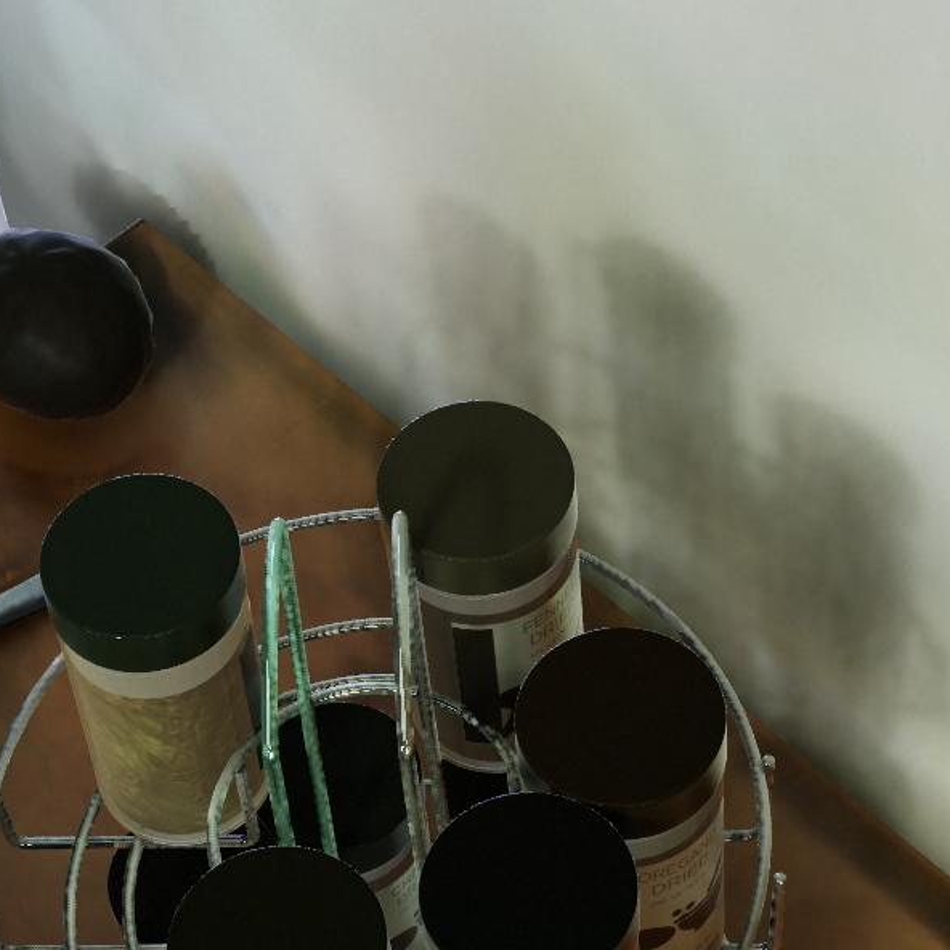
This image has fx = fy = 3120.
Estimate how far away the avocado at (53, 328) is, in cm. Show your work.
Actual size: about 6.0 cm
Edge pixels: (53, 231), (53, 420)
Size in the image = 420 - 231 = 189 px
Distance = focal length * actual size / size in the image = 3120 * 6.0 / 189 = 99.0 cm
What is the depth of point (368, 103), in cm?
86.4
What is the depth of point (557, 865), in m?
0.62
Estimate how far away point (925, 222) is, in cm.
68.3
